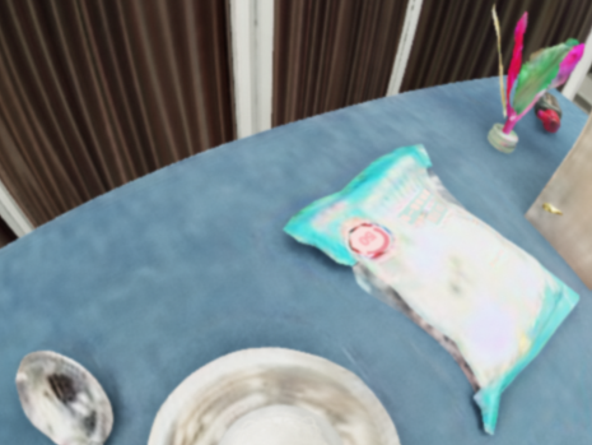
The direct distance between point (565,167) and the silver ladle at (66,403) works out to 452 mm.
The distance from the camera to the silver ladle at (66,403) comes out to 179 mm.
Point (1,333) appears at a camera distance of 209 mm.
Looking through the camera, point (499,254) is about 245 mm away.
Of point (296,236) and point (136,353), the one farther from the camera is point (296,236).
